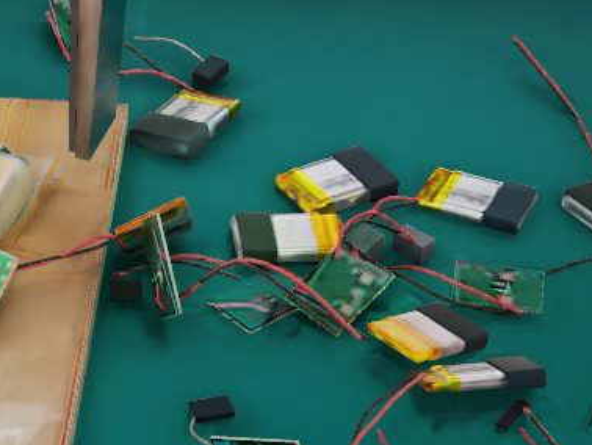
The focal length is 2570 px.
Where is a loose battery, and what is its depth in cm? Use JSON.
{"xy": [492, 207], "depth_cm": 73.0}
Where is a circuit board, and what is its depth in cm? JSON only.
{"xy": [152, 224], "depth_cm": 68.3}
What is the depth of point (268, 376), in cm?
67.3
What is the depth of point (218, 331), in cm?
68.9
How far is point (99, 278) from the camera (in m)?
0.698
